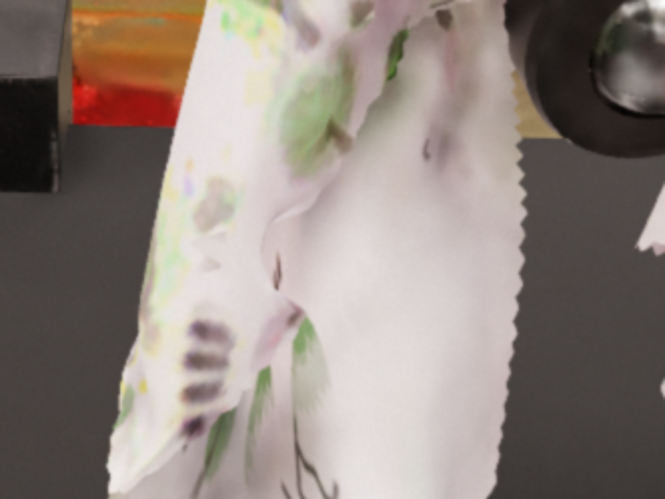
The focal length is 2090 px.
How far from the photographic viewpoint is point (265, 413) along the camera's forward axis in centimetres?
27.1

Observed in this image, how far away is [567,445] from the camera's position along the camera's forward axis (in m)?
0.49

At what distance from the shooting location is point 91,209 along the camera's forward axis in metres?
0.56

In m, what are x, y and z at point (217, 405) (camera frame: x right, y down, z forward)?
(-0.013, 0.018, 0.238)

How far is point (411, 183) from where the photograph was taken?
0.851 feet

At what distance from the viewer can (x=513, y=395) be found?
504 mm

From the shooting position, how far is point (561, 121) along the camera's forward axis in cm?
23.6

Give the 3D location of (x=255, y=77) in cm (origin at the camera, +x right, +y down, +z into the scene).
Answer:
(-0.8, -1.8, 22.2)

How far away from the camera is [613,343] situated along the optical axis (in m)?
0.53

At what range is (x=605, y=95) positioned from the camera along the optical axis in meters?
0.24

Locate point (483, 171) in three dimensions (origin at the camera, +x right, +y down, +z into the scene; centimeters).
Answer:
(1.9, -1.0, 25.9)

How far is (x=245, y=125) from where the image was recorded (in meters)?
0.22
